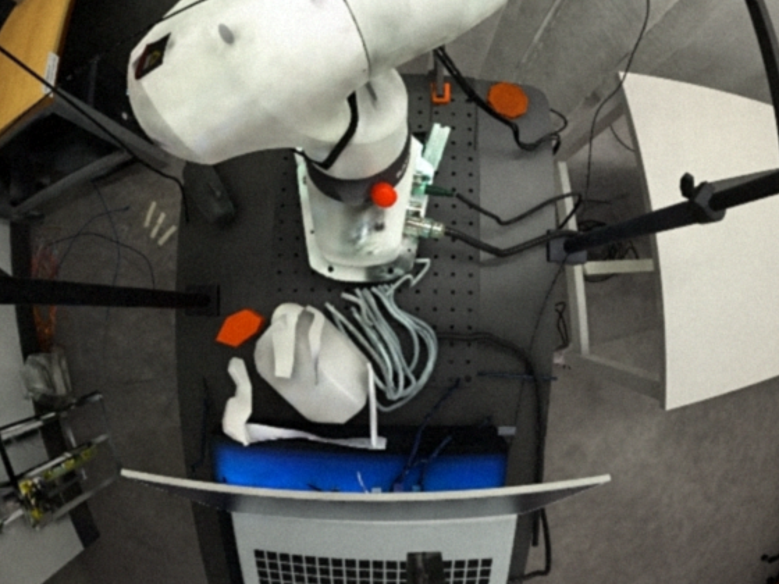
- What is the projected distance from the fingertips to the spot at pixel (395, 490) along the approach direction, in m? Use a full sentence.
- Along where the gripper points, the separation between its tips and the spot at pixel (395, 490) is 0.355m.
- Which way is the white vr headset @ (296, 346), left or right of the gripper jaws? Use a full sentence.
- Relative to the end effector, the white vr headset @ (296, 346) falls on the left.
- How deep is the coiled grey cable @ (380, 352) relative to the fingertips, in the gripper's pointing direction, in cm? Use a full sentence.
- The forward offset of the coiled grey cable @ (380, 352) from the gripper's fingertips along the tool axis is 43.9cm.
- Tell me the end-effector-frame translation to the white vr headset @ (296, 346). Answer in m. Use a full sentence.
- The fingertips will meet the white vr headset @ (296, 346) after a gripper-frame move of 0.138m to the left, 0.037m up and 0.348m forward.
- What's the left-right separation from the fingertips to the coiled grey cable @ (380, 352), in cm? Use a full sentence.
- To line the gripper up with the coiled grey cable @ (380, 352), it needs to move 4.1cm to the left.
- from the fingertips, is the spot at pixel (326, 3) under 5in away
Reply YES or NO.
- NO.
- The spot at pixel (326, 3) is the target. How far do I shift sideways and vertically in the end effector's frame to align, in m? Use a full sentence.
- The in-plane displacement from the gripper axis to the spot at pixel (326, 3) amounts to 0.044m to the left and 0.245m up.
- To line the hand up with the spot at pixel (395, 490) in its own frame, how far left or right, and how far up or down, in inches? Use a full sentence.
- Aligning the claw with the spot at pixel (395, 490) in gripper coordinates takes 0.7in to the left and 6.1in down.
